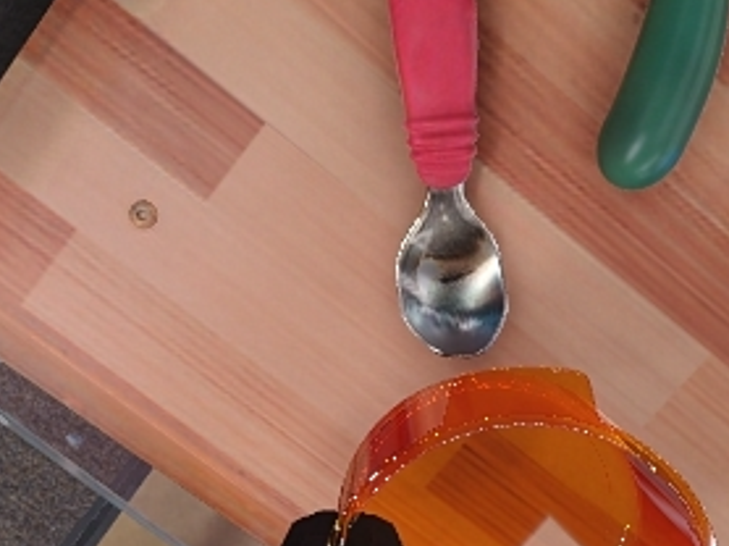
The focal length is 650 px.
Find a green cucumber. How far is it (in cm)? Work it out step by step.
Position in the image: (685, 56)
Opposite edges: (637, 41), (718, 68)
Size in pixels = √((718 - 637)² + (68 - 41)²) = 85 px
Real size ≈ 2.1 cm
Depth = focal length × real size / size in pixels = 650 × 2.1 / 85 = 16.1 cm
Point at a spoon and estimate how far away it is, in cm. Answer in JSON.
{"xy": [433, 24], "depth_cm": 16.2}
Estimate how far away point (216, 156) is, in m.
0.187
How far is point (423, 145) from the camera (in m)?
0.168
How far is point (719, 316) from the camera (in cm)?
19.5
